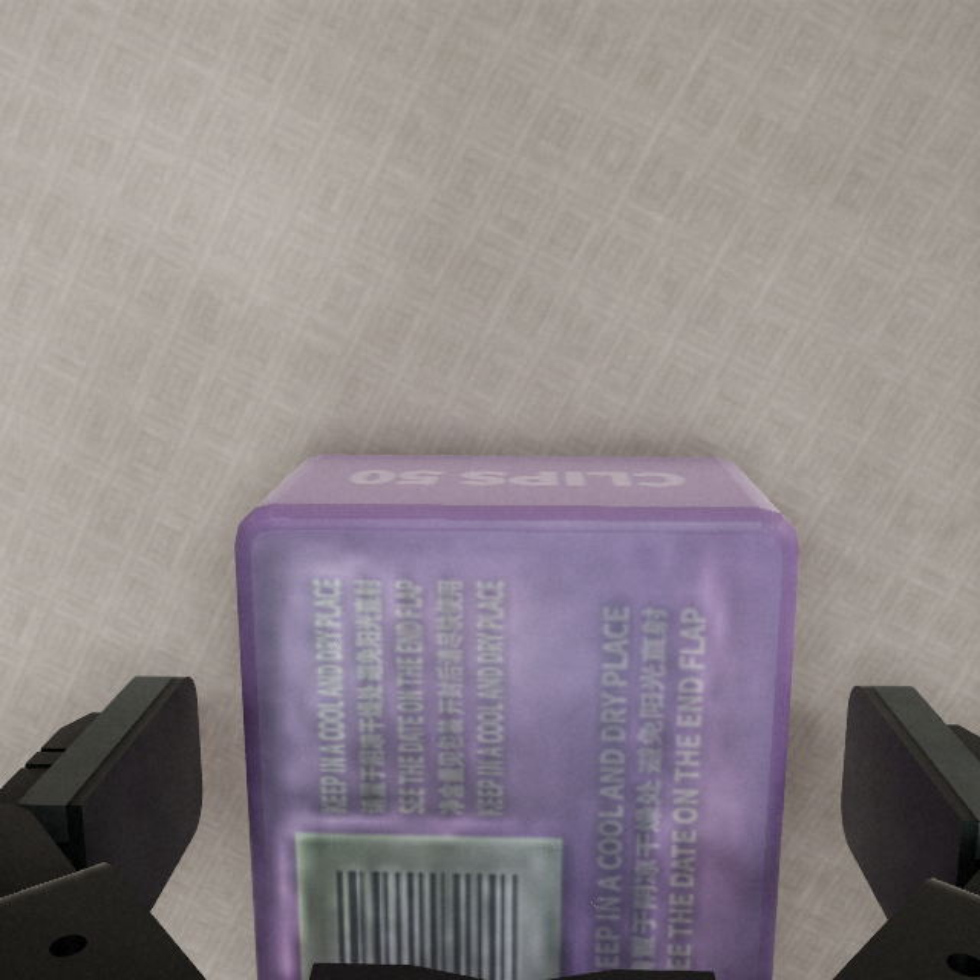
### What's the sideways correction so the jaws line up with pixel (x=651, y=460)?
Right: 0.7 inches

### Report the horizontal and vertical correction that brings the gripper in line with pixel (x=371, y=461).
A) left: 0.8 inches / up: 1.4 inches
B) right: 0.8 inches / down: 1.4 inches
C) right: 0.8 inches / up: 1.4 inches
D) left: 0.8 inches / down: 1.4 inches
A)

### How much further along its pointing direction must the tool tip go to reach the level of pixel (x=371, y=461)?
0.4 inches

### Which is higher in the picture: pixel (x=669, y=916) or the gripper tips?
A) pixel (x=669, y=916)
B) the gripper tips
B)

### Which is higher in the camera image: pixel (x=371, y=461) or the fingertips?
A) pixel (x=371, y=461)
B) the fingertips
A)

